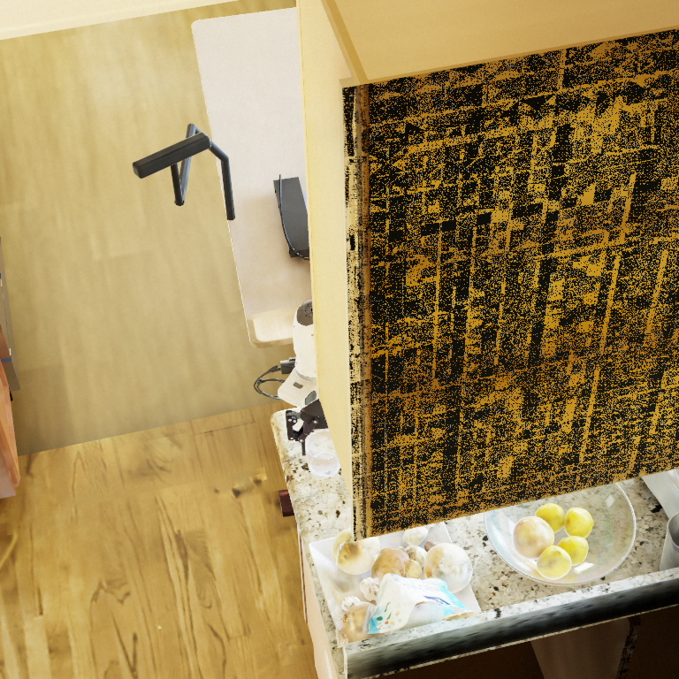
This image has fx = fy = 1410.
From the viewpoint of this photo, the yellow lemon at [577, 527] is 2.73 m away.
The distance of the pale onion at [454, 574] from the yellow lemon at [577, 527] is about 0.27 m.
The pale onion at [454, 574] appears at a camera distance of 2.64 m.
